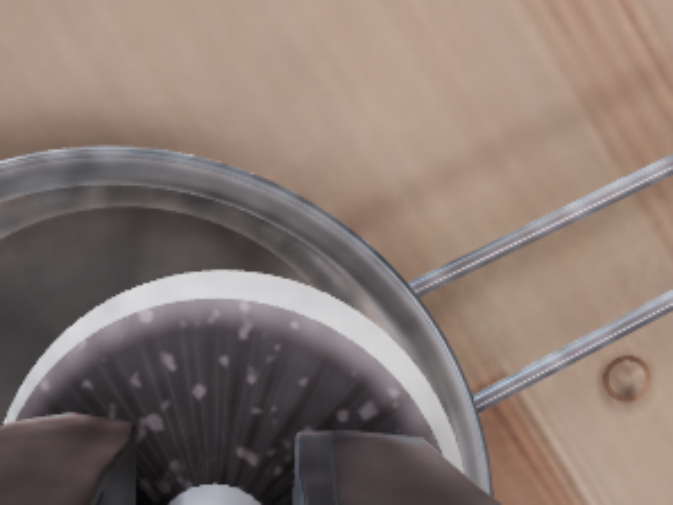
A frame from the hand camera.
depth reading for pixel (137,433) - 95 mm
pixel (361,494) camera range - 76 mm
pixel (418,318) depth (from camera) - 138 mm
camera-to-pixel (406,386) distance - 98 mm
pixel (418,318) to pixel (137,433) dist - 52 mm
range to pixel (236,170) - 132 mm
